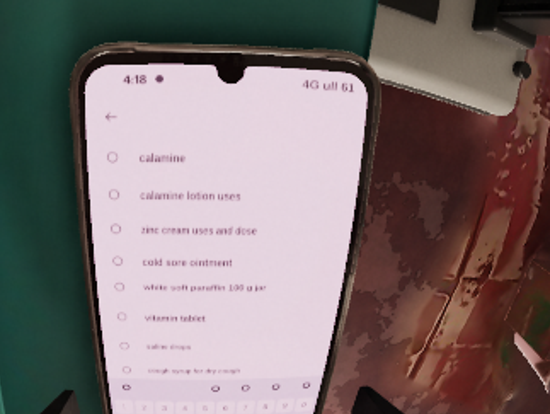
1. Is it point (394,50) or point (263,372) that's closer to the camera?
Point (263,372).
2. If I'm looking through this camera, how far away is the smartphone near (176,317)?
~11.8 centimetres.
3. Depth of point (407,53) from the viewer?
~83.2 centimetres.
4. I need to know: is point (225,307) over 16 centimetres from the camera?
Nope.
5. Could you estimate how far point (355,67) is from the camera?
~10.4 centimetres.
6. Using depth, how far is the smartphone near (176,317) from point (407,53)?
~84.7 centimetres.
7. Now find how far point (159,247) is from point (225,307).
~2.6 centimetres.
